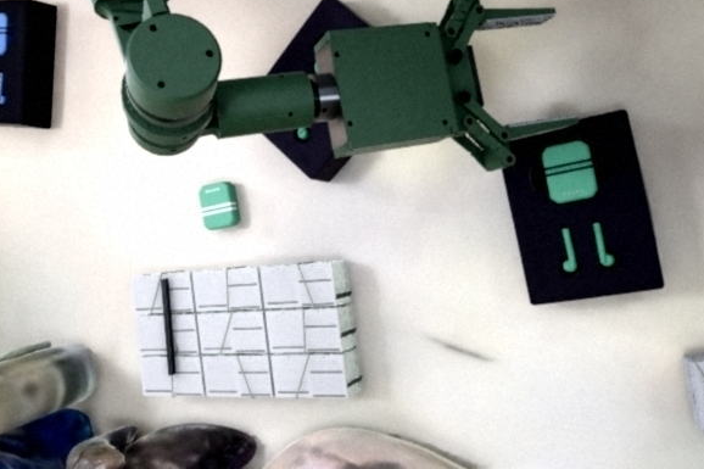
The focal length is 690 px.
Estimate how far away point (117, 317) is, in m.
0.900
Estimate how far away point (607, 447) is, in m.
0.675
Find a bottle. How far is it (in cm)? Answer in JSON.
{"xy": [18, 384], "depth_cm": 79.7}
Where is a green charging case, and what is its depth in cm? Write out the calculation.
Pixel: (212, 195)
Endpoints: (215, 182), (223, 228)
Size in the image = √((223 - 215)² + (228 - 182)²) = 47 px
Actual size ≈ 5.5 cm
Depth = focal length × actual size / size in the image = 690 × 5.5 / 47 = 80.7 cm
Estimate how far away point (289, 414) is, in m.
0.808
